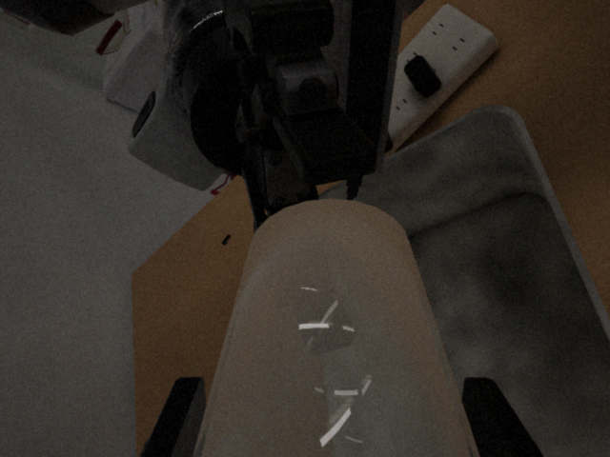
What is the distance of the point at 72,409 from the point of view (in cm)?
77.4

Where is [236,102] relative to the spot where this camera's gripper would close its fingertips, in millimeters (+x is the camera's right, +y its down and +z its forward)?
(-42, -111, 86)

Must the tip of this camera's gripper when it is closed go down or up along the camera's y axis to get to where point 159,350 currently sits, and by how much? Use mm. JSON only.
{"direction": "down", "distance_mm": 204}

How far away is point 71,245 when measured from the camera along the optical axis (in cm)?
95.0

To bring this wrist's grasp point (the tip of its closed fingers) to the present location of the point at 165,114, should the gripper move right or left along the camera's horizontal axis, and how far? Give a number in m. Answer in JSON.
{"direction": "left", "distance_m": 0.097}

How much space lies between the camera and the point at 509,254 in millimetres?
425

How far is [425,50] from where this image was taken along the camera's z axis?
20.88 inches

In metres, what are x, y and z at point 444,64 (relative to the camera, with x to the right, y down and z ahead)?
(0.173, -0.204, 0.506)

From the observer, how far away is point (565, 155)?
0.417 metres

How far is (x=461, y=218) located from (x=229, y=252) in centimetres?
43.7

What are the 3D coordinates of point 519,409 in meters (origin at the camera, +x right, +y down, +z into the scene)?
(0.203, 0.171, 0.384)

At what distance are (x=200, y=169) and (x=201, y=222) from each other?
0.576 metres

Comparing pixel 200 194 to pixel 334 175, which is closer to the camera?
pixel 334 175

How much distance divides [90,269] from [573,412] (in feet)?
3.107

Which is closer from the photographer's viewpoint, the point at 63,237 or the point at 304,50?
the point at 304,50

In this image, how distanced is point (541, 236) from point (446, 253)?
0.099 m

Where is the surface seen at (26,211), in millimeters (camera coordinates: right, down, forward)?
(-624, -37, 914)

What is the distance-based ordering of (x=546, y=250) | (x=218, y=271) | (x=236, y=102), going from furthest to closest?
(x=218, y=271), (x=546, y=250), (x=236, y=102)

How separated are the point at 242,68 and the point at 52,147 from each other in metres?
1.087

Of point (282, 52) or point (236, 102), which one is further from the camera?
point (236, 102)

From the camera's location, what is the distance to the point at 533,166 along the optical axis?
35.9 centimetres

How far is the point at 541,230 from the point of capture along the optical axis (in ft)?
1.344

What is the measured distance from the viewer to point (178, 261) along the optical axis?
2.867ft

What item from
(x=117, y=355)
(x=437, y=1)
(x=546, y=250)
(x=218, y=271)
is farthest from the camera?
(x=117, y=355)

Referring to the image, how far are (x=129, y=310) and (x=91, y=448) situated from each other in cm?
29.9

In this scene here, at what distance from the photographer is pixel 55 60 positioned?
122.9cm

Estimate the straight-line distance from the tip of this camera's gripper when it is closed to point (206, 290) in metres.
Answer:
0.691
